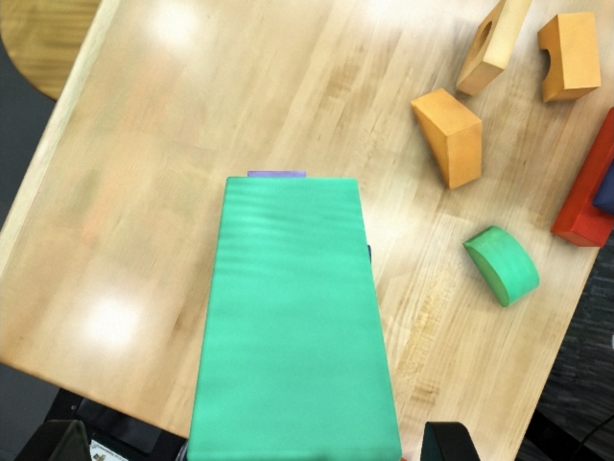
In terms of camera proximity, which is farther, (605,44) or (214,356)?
(605,44)

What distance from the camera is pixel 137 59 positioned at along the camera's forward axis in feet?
1.527

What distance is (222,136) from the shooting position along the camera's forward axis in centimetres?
46.6

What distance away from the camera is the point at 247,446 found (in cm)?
7.4

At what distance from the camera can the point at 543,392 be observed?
4.718 feet

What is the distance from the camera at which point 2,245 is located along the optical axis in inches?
18.14

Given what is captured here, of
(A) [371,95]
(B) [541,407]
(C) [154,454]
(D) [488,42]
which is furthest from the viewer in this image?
(B) [541,407]

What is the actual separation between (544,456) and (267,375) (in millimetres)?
1718

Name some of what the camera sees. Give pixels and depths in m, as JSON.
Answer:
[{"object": "orange arch block", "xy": [570, 74], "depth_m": 0.434}, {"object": "long red block", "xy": [584, 231], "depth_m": 0.434}, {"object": "green triangle block", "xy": [282, 277], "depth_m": 0.099}, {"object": "green half round block", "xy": [503, 266], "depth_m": 0.430}, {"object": "orange triangle block", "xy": [456, 121], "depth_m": 0.428}]

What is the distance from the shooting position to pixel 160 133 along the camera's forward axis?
1.526 feet

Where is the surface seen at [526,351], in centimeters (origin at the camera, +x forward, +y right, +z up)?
(47.0, 23.5, -12.9)

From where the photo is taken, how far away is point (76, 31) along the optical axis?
766 mm

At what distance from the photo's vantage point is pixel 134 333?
1.517 feet

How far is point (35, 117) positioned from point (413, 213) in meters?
1.413

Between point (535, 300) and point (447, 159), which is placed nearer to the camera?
point (447, 159)

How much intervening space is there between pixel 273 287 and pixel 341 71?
1.370ft

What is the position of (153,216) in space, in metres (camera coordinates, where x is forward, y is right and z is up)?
(0.464, -0.162, 0.015)
